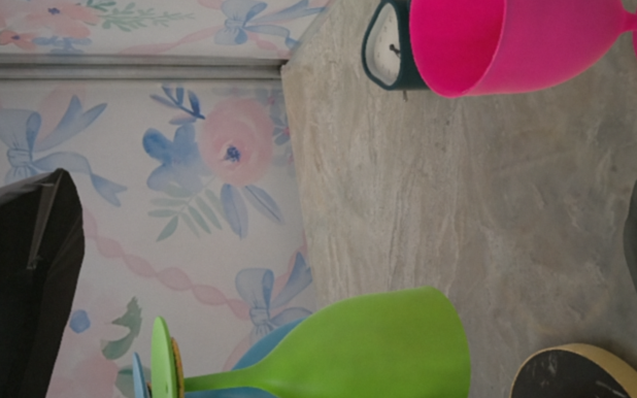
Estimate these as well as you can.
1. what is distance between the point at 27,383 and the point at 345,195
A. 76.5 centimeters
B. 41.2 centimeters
A
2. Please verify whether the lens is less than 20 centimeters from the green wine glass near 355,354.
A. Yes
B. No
B
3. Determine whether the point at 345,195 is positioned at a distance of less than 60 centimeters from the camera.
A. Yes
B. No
B
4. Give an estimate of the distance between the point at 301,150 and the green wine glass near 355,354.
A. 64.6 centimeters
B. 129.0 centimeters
A
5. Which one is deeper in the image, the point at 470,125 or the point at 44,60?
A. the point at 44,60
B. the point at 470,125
A
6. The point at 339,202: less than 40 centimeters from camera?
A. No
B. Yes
A
